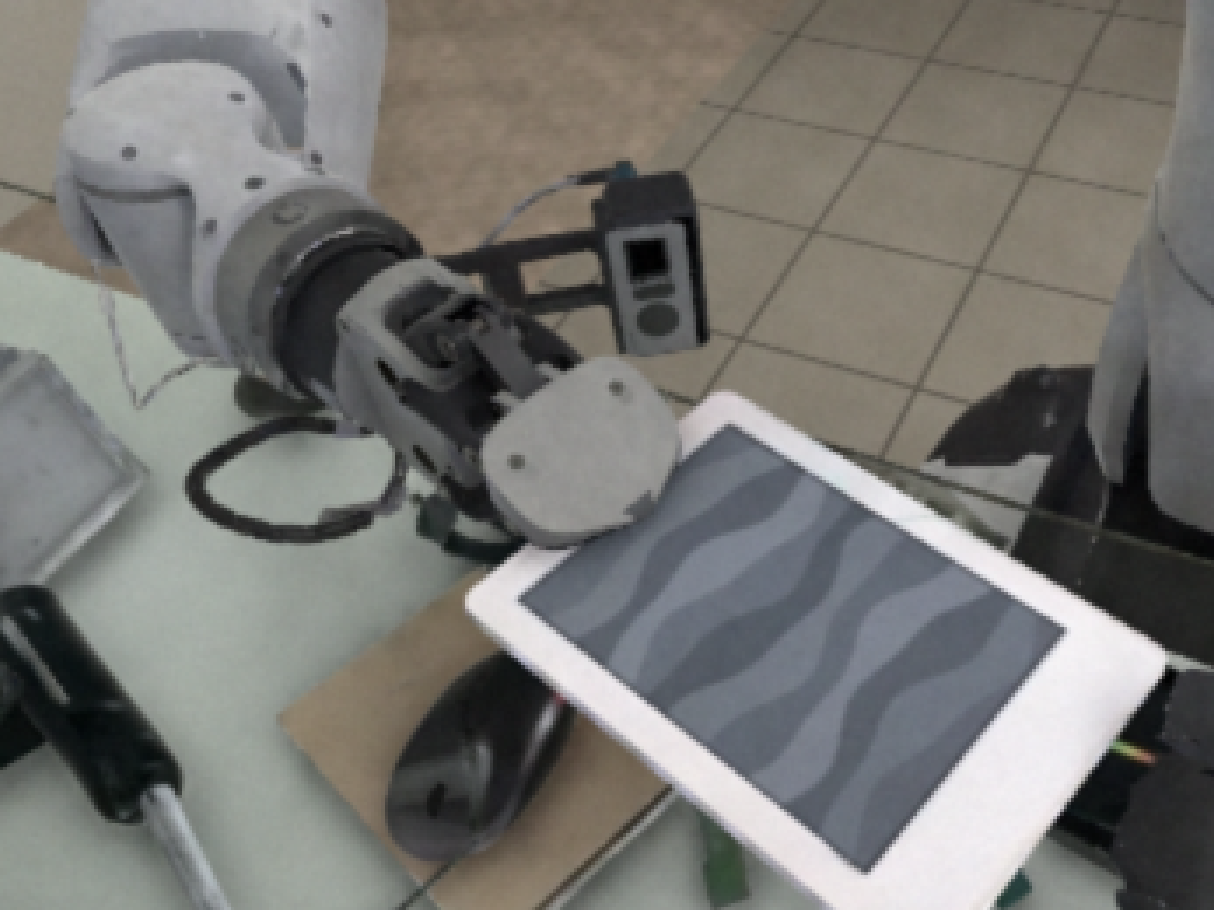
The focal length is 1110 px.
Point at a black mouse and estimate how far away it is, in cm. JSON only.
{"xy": [460, 743], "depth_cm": 44.9}
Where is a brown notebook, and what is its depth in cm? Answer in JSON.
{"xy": [484, 883], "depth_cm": 44.5}
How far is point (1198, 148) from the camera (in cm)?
55.0
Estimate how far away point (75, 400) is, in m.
0.565
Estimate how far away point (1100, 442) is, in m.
0.804
